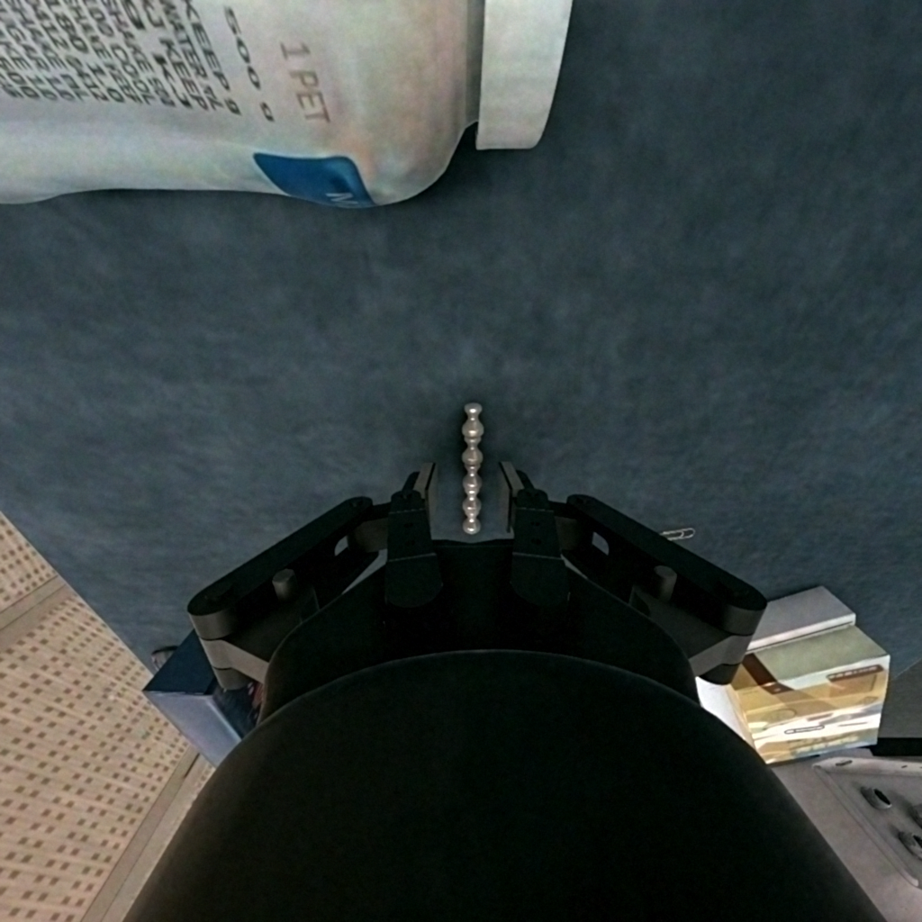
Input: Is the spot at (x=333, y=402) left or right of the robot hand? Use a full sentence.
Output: For alignment with the spot at (x=333, y=402), the direction of travel is left.
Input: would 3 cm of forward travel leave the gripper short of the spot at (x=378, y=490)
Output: no
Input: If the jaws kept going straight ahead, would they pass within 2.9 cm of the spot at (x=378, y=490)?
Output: no
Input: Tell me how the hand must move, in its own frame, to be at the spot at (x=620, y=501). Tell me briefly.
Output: Move 96 mm right, 20 mm down and 16 mm forward.
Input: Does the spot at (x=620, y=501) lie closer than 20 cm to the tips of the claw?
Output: yes
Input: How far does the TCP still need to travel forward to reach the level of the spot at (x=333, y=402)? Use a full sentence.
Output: The approach depth from the fingertips to the spot at (x=333, y=402) is about 8 mm.
